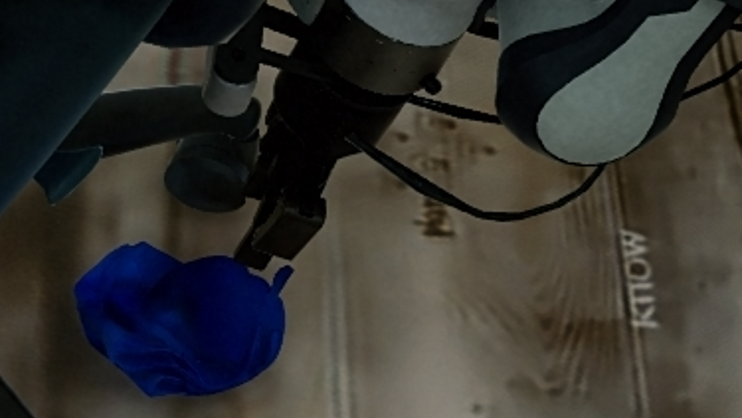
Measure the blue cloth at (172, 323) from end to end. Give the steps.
Actual size ≈ 13.5 cm
Edges: (77, 308), (282, 342)
Size in pixels = √((282 − 77)² + (342 − 308)²) = 208 px
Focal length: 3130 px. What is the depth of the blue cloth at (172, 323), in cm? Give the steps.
Distance = focal length × actual size ÷ size in pixels = 3130 × 13.5 ÷ 208 = 203.1 cm
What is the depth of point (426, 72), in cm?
183.6
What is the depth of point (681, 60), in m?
1.71
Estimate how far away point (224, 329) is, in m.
2.03
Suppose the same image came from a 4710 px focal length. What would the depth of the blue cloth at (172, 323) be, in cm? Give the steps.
Distance = focal length × actual size ÷ size in pixels = 4710 × 13.5 ÷ 208 = 305.7 cm
